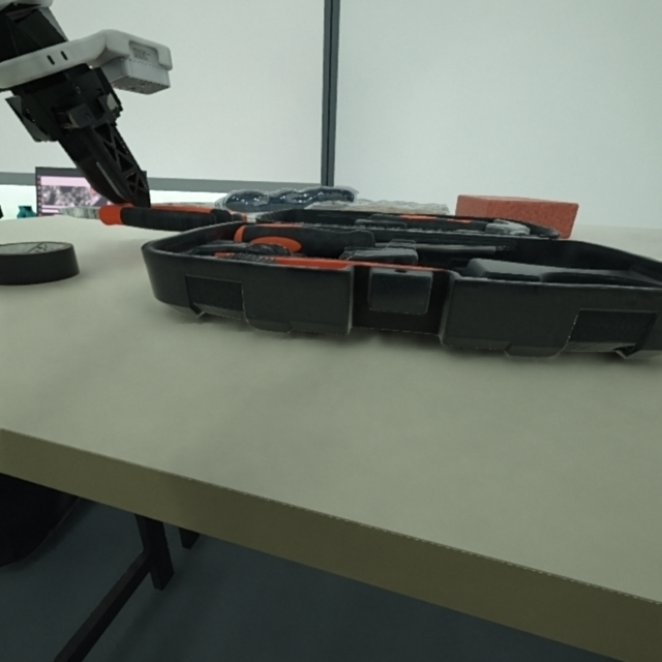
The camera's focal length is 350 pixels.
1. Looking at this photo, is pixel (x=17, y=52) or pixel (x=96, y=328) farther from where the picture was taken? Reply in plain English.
The more distant is pixel (x=17, y=52).
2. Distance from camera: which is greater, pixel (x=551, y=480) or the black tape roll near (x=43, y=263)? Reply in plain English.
The farther one is the black tape roll near (x=43, y=263).
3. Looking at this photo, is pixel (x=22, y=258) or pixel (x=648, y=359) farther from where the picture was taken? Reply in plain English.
Pixel (x=22, y=258) is farther.
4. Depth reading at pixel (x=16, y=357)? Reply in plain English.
Somewhere near 0.128m.
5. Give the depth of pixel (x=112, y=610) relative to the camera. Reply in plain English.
Roughly 0.634m from the viewpoint.
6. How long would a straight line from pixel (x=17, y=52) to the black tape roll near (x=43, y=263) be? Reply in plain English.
Approximately 0.136m.
